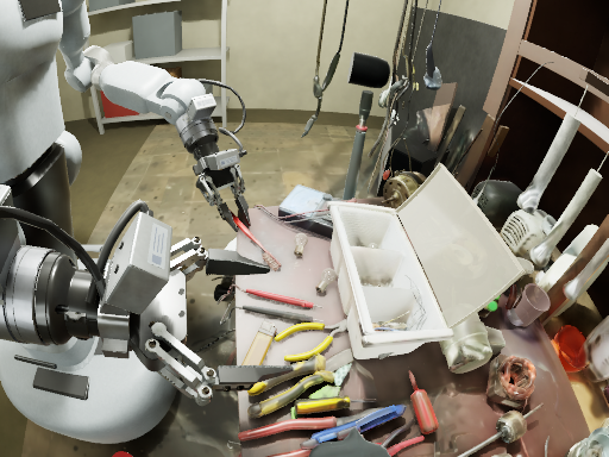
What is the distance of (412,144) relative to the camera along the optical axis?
58.22 inches

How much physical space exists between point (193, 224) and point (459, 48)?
1628 mm

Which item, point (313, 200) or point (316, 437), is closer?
point (316, 437)

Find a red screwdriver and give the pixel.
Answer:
(422, 405)

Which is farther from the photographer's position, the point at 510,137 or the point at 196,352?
the point at 196,352

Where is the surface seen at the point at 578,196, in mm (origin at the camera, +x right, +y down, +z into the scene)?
(426, -49, 342)

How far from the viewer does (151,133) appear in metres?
1.96

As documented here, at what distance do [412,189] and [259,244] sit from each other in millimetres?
324

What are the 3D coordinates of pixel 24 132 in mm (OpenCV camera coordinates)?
(-350, -120, 258)

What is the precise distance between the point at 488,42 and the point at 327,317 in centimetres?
143.7

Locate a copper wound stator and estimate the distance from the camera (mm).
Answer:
(506,363), 364 mm

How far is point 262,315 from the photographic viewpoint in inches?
17.91

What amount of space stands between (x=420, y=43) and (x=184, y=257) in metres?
2.10

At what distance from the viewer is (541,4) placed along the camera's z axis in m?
0.41

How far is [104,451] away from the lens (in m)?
0.59

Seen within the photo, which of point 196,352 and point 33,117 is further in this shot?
point 196,352

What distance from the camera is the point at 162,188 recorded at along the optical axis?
1.50 metres

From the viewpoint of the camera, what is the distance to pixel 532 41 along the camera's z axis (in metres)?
0.48

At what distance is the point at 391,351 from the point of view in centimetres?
40.0

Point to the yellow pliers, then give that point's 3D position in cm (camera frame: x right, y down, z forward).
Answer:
(297, 327), at (-1.0, 14.6, 43.6)
